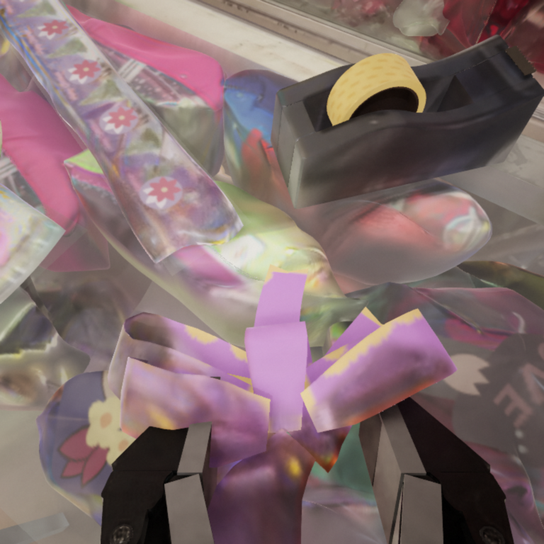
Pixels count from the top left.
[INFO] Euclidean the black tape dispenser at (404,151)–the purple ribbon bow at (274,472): 18.2 centimetres.
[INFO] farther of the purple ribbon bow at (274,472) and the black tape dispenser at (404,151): The black tape dispenser.
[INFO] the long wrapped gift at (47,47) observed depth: 28.1 centimetres.
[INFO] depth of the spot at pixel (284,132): 22.1 centimetres.
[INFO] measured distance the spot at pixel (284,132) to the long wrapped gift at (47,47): 20.0 centimetres.
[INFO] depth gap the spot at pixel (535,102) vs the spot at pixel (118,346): 6.4 centimetres.
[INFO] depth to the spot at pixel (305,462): 10.5 centimetres.
